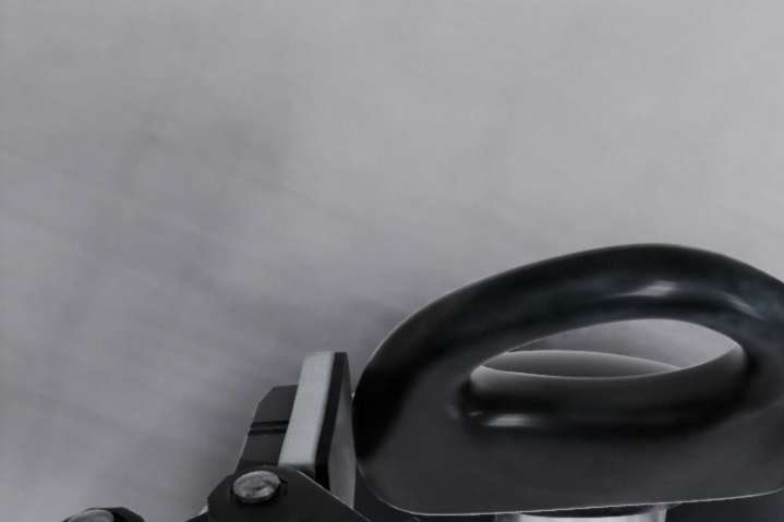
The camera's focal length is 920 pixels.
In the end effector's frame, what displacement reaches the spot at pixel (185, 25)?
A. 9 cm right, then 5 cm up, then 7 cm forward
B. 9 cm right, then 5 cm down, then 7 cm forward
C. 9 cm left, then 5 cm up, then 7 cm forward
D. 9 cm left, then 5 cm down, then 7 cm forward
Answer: C.
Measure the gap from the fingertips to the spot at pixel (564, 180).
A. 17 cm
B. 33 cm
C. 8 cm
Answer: C.
